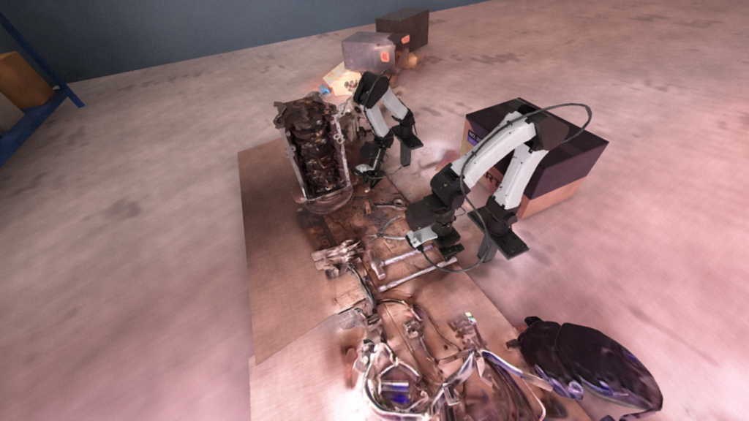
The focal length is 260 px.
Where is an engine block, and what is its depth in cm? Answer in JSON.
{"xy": [313, 137], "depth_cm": 99.9}
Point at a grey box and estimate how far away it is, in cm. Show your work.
Position in the image: (366, 52)
Opposite edges: (342, 50), (408, 54)
Size in pixels = √((408 − 342)² + (54 − 50)²) = 66 px
Real size ≈ 59.4 cm
Distance = focal length × real size ÷ size in pixels = 260 × 59.4 ÷ 66 = 234.0 cm
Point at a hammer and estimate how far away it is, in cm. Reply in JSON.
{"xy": [376, 261], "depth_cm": 99.0}
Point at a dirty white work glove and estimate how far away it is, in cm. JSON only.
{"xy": [340, 267], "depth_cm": 100.6}
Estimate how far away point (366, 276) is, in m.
0.955
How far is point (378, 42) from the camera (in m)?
2.201
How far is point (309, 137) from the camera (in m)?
0.997
